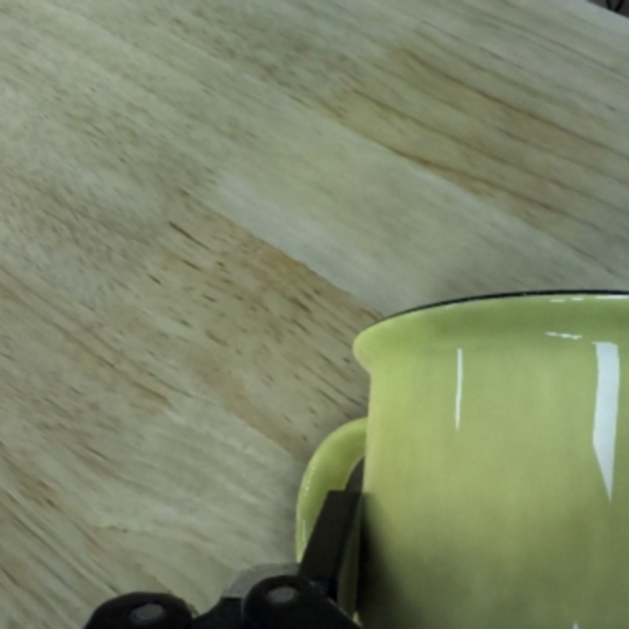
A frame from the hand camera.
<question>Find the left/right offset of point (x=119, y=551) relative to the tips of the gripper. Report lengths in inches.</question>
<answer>With respect to the gripper tips, the lateral displacement of point (x=119, y=551) is 4.7 inches left.</answer>
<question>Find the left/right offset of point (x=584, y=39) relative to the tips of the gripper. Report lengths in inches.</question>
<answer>With respect to the gripper tips, the lateral displacement of point (x=584, y=39) is 0.9 inches right.</answer>
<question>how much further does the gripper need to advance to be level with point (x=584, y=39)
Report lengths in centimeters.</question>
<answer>The axial distance from the jaws to point (x=584, y=39) is 11.6 centimeters.</answer>
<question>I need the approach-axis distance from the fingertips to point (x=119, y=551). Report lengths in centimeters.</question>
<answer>Along where the gripper points, the separation between its tips and point (x=119, y=551) is 3.6 centimeters.</answer>
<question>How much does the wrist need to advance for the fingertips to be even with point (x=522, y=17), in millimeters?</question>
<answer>Along where the gripper points, the separation between its tips and point (x=522, y=17) is 124 millimeters.</answer>
